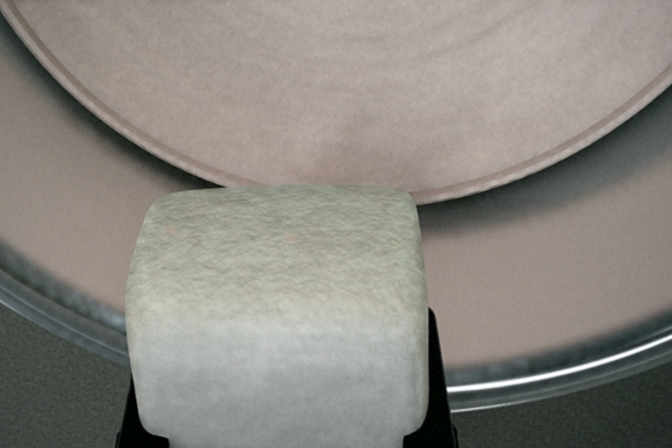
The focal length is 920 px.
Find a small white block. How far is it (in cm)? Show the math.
Location: (301, 357)
Endpoints: (125, 329), (428, 329)
Size in pixels = 428 − 125 = 303 px
Real size ≈ 3.4 cm
Depth = focal length × real size ÷ size in pixels = 920 × 3.4 ÷ 303 = 10.3 cm
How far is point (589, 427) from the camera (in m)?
0.440
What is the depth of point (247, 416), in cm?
10.7
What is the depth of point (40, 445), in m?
0.446
